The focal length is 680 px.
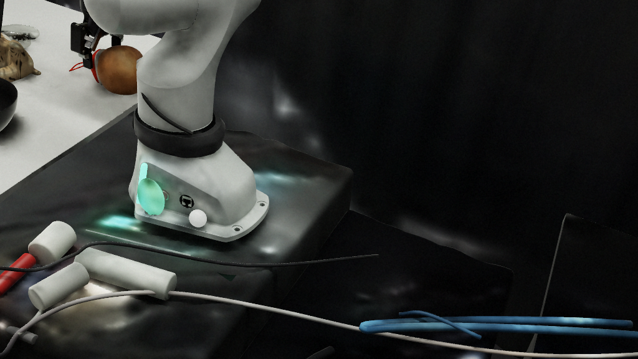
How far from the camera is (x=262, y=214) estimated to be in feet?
3.448

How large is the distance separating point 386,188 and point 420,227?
145mm

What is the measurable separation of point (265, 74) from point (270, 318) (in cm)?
102.0

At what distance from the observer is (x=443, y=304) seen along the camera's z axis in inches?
42.13

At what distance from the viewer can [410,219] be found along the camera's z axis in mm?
1915

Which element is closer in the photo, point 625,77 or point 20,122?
point 20,122

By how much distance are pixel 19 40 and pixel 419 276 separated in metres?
1.051

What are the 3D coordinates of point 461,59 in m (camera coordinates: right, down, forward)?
(0.342, -0.288, 1.627)

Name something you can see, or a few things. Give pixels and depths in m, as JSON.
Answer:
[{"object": "thick white cylinder", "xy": [48, 239], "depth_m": 0.920}]

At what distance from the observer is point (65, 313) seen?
0.872 m

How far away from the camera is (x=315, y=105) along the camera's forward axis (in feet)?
6.141

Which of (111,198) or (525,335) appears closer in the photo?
(111,198)

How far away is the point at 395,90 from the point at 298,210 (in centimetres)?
73.5

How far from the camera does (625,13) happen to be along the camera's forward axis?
144.2cm

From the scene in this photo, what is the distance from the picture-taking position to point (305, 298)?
1.037m

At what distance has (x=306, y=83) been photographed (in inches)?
72.50

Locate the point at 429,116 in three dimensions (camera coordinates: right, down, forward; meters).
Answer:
(0.283, -0.162, 1.735)

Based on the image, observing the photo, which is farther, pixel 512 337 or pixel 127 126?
pixel 512 337
